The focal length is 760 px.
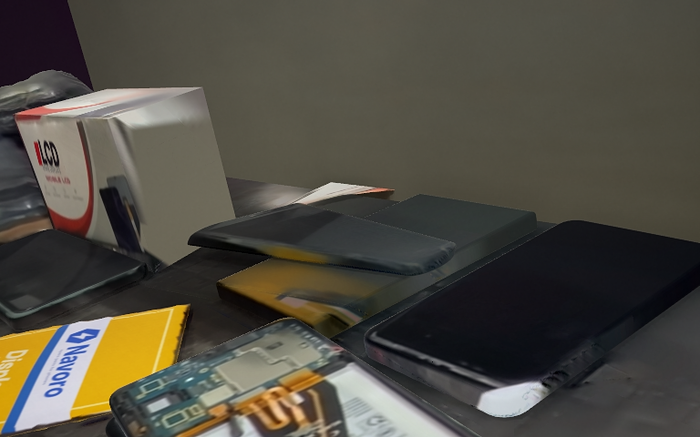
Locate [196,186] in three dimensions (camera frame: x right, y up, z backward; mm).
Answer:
(-94, 20, -463)

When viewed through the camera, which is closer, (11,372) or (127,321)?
(11,372)

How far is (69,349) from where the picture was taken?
0.336 metres

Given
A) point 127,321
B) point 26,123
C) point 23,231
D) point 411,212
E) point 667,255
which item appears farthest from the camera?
point 23,231

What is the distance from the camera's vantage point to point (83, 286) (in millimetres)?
414

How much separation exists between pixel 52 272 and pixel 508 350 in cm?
29.9

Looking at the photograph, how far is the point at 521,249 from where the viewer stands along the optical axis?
0.341 m

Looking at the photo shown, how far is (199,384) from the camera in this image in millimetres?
263

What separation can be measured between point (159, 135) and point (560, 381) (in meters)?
0.280

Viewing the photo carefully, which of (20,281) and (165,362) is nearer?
(165,362)

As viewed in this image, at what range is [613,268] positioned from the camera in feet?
1.000

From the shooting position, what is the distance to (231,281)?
0.371 meters

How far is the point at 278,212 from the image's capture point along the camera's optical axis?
0.447 metres

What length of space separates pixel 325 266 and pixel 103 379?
11.3 cm

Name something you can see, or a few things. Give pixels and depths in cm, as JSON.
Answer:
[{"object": "black phone", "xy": [91, 271], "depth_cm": 43.6}]

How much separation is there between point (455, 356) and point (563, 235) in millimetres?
113

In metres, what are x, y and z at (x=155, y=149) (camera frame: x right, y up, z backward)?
(-0.111, 0.039, -0.434)

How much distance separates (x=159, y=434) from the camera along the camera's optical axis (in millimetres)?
237
